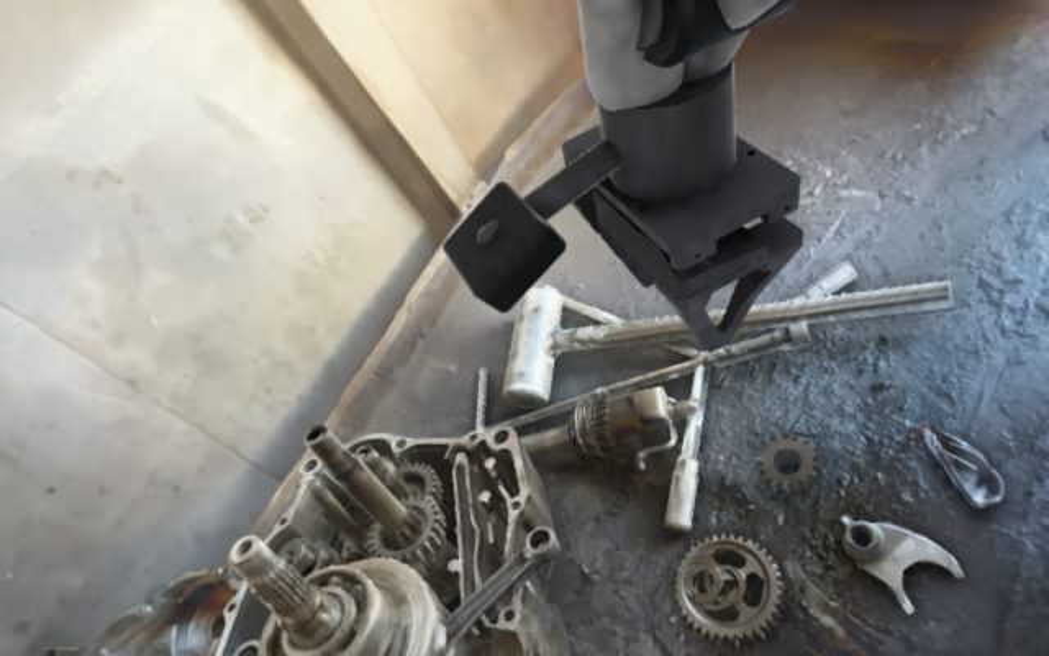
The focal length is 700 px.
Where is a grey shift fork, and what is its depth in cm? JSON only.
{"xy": [887, 561], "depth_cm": 41.0}
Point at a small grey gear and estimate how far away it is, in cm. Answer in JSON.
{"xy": [795, 484], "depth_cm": 44.4}
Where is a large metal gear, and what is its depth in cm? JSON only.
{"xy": [697, 617], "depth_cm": 43.1}
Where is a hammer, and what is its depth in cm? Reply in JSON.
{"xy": [541, 341], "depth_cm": 58.4}
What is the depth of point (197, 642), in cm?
53.5
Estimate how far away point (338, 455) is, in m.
0.381
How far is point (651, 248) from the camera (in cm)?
30.8
